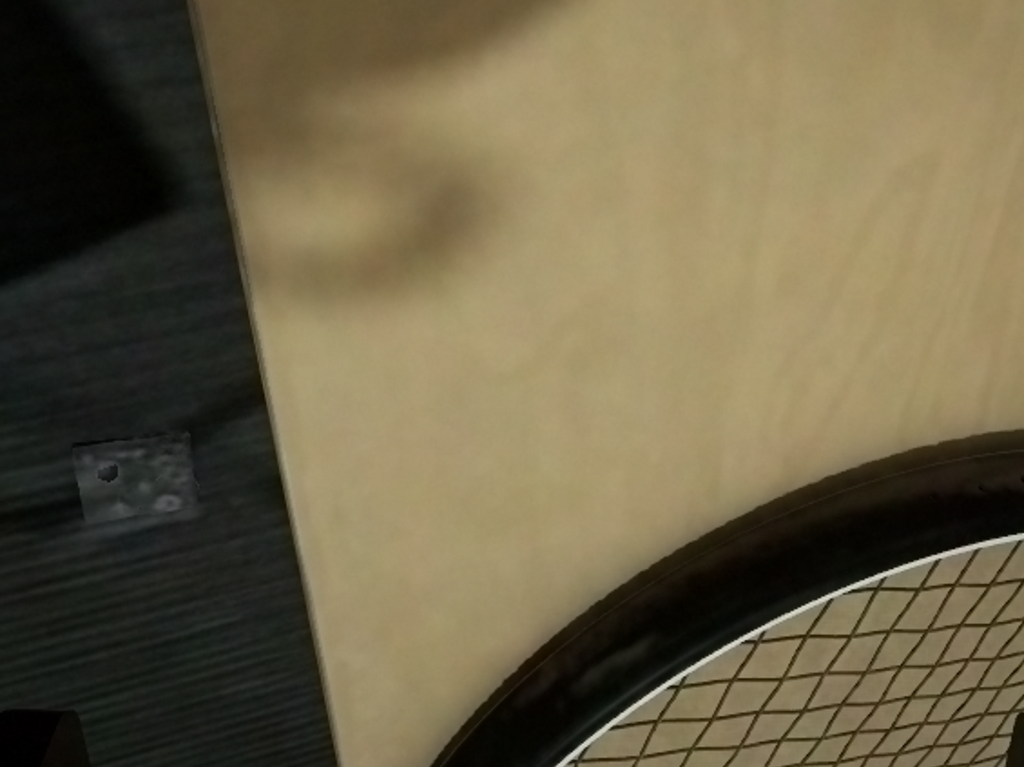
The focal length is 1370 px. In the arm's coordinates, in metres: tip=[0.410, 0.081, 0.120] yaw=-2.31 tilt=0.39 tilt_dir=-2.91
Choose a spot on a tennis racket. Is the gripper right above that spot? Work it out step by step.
Tennis racket: at (745, 592)
Going straight down, the gripper lands at: (343, 114)
Gap right in the image ≈ 0.072 m
Gap up in the image ≈ -0.136 m
Image right, in the arm's axes = (cos(yaw), sin(yaw)) = (cos(-2.31), sin(-2.31)) = (-0.674, -0.739)
Image up, in the arm's axes = (-sin(yaw), cos(yaw)) = (0.739, -0.674)
Move = gap right × image right + gap up × image up = 0.072 × (-0.674, -0.739) + (-0.136) × (0.739, -0.674) = (-0.149, 0.038) m
New position = tip + move = (0.410, 0.081) + (-0.149, 0.038) = (0.261, 0.119) m
Distance to move = √((-0.149)² + 0.038²) = 0.154 m
Lined up (within 0.02 m)? 0.154 ≥ 0.02, so no
